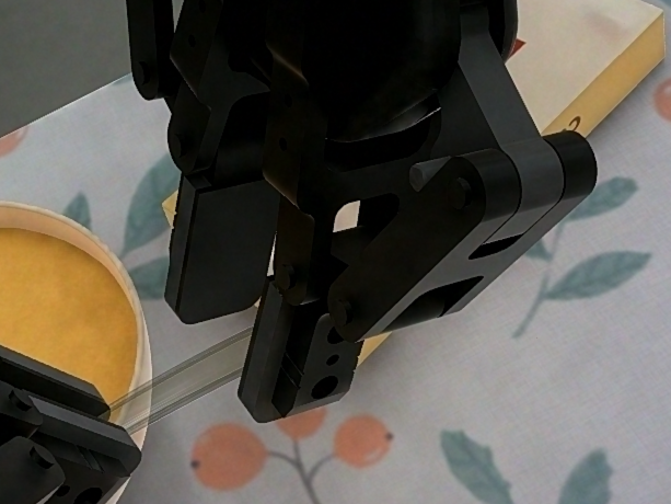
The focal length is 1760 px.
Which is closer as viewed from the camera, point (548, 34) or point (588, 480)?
point (588, 480)

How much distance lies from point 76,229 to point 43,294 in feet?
0.07

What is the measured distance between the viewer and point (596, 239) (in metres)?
0.53

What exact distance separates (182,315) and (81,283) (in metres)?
0.11

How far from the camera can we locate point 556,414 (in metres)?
0.49

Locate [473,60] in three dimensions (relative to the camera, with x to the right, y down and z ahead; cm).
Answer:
(2.3, -3.2, 29.4)

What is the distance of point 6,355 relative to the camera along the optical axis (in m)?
0.35

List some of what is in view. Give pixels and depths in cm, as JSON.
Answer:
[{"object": "grey spoon", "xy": [178, 380], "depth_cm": 37.9}]

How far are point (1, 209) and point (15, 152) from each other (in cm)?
9.1

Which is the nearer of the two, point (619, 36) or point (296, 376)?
point (296, 376)

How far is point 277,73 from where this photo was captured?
317mm

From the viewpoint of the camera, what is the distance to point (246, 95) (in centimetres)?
35.3

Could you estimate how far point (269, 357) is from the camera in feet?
1.17

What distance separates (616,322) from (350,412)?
0.266ft

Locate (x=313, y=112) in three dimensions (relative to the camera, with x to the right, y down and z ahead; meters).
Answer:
(-0.004, -0.025, 0.313)

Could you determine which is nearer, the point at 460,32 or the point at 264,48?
the point at 460,32

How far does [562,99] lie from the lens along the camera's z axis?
0.53 m

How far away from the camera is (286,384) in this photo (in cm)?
36.0
